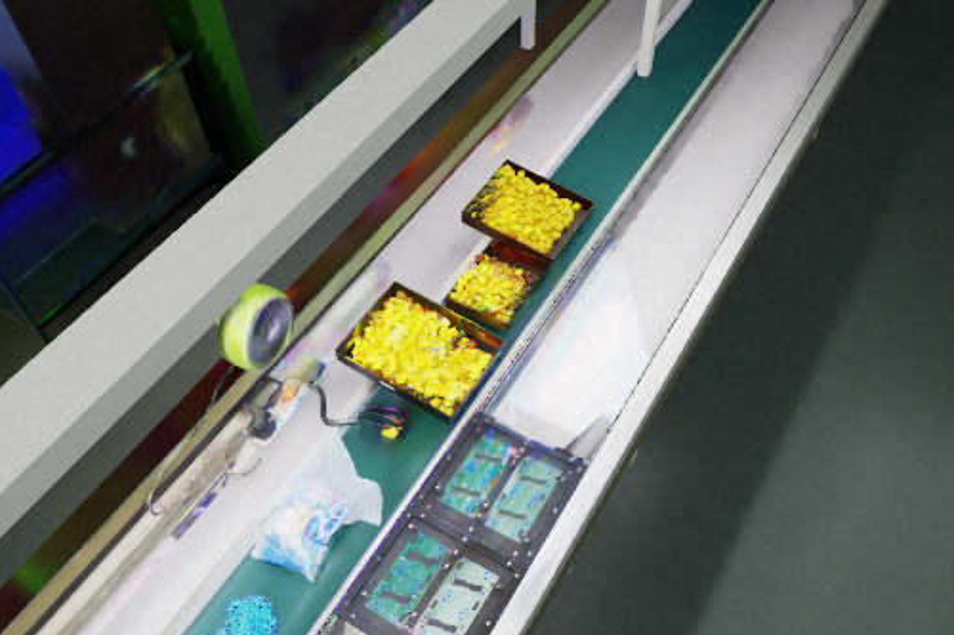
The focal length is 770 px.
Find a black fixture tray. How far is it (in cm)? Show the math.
Position in the image: (458, 540)
Edge pixels: (372, 558), (492, 629)
Size in the image = sqrt((492 - 372)**2 + (629 - 558)**2) = 139 px
Physical size ~ 26.1 cm
Distance from the camera = focal length * physical size / size in the image = 770 * 26.1 / 139 = 144.6 cm
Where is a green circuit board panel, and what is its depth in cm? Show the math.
Position in the image: (407, 573)
Edge pixels: (382, 617), (434, 539)
Size in the image = sqrt((434 - 382)**2 + (617 - 539)**2) = 94 px
Physical size ~ 17.7 cm
Distance from the camera = focal length * physical size / size in the image = 770 * 17.7 / 94 = 145.0 cm
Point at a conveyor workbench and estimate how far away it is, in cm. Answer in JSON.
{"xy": [575, 523], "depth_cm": 145.7}
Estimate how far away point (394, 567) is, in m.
1.46
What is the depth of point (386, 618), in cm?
139.7
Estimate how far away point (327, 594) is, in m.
1.43
